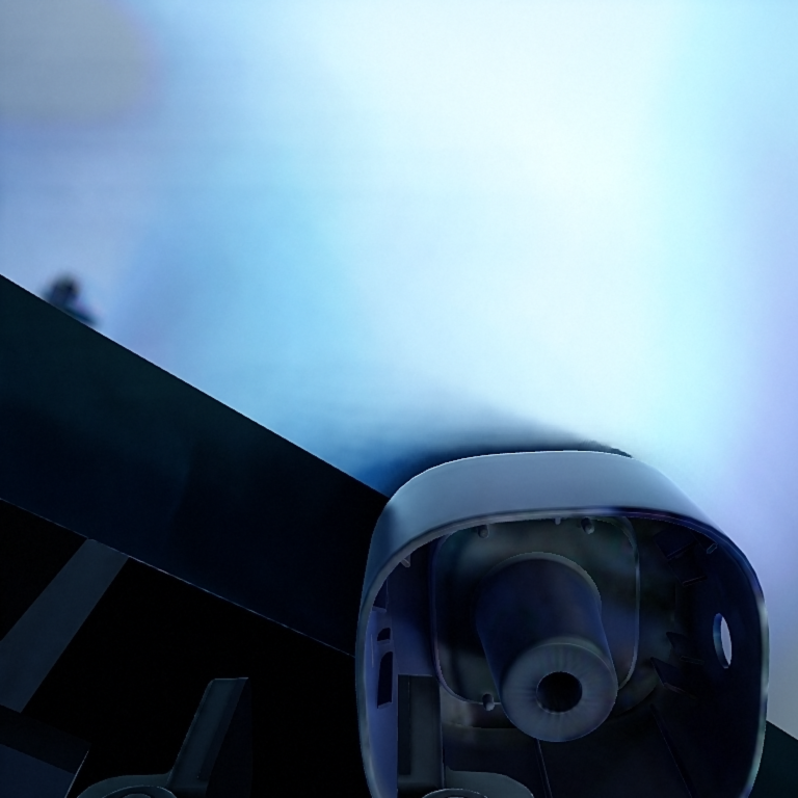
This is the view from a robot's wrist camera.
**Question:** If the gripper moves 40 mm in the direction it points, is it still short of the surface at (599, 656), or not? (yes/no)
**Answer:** no

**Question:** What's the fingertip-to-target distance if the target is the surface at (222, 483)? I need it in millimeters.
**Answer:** 73 mm

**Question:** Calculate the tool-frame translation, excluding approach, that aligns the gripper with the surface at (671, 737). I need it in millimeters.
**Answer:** 78 mm to the right / 29 mm down

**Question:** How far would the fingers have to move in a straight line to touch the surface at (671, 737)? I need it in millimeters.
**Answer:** 97 mm

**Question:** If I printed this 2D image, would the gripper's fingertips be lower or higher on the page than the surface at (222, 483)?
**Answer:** lower

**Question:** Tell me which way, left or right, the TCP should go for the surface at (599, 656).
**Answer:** right

